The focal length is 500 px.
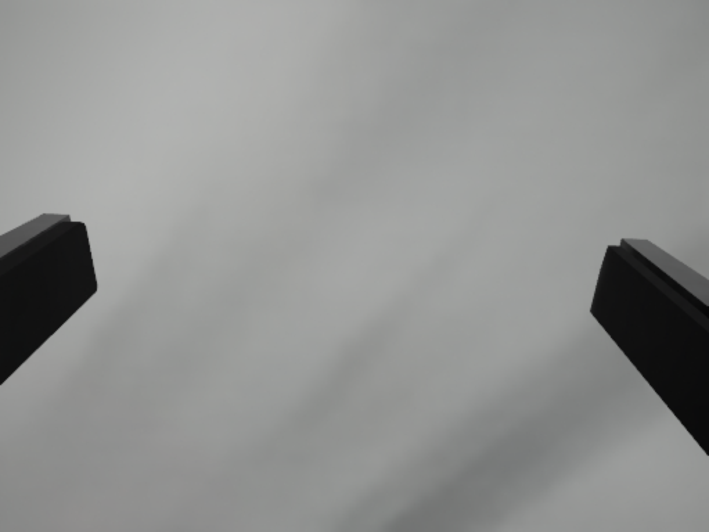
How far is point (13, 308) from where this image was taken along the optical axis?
0.06 meters

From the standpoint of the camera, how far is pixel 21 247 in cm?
6.9

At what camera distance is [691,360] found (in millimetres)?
59

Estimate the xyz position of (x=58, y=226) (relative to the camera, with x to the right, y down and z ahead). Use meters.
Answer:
(-0.045, -0.006, 0.076)

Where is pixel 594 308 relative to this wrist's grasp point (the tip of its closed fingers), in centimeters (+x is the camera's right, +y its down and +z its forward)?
(4.1, 0.7, 0.1)

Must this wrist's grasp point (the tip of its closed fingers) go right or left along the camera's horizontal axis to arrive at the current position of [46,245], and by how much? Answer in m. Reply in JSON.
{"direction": "left", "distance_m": 0.041}

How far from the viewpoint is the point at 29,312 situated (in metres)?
0.07

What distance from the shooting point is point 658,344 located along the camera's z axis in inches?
2.57

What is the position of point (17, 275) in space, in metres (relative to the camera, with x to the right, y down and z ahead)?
(-0.043, 0.001, 0.063)

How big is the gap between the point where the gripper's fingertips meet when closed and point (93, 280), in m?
0.04

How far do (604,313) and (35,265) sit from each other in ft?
0.27

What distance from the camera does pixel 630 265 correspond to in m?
0.07

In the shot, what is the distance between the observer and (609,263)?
3.08 inches

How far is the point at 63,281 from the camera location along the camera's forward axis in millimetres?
74

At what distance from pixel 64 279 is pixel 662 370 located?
0.273ft

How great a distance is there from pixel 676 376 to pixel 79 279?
84 millimetres

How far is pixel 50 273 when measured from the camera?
70 mm

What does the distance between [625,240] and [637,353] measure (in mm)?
19

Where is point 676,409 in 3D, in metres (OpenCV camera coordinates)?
(0.039, 0.017, 0.061)
